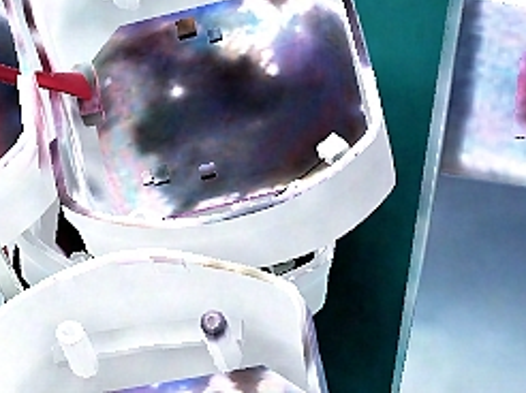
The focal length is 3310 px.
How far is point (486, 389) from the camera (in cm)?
62.2
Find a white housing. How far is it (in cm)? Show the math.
Pixel: (240, 95)
Endpoints: (49, 101), (363, 38)
Size in pixels = sqrt((363 - 49)^2 + (101 - 38)^2) = 320 px
Real size: about 6.6 cm
Distance = focal length * real size / size in pixels = 3310 * 6.6 / 320 = 68.3 cm
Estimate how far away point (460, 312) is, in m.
0.598
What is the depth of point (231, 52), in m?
0.694
